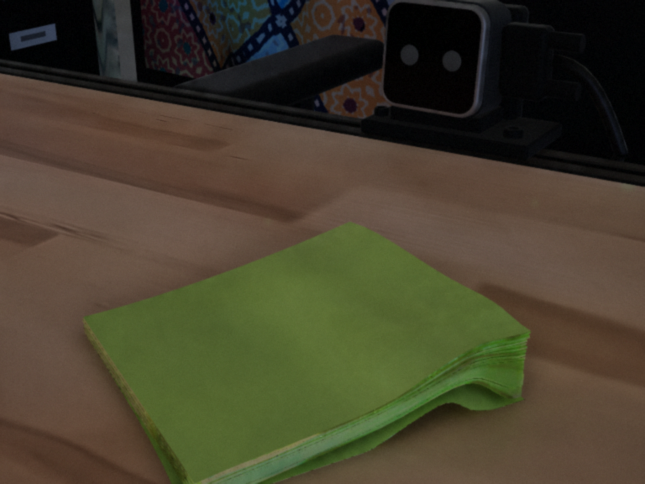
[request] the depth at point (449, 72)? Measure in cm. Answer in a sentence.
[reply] The distance from the camera to point (449, 72) is 37.0 cm.
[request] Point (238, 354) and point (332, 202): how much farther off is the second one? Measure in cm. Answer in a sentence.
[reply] How much farther point (332, 202) is than point (238, 354) from the camera: 10.7 cm.
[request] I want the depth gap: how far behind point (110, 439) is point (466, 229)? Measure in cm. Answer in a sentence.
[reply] Point (466, 229) is farther from the camera than point (110, 439) by 10.1 cm.
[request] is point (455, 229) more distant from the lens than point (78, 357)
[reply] Yes
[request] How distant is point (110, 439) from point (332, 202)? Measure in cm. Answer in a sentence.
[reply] Measured point to point, point (332, 202) and point (110, 439) are 14.4 cm apart.
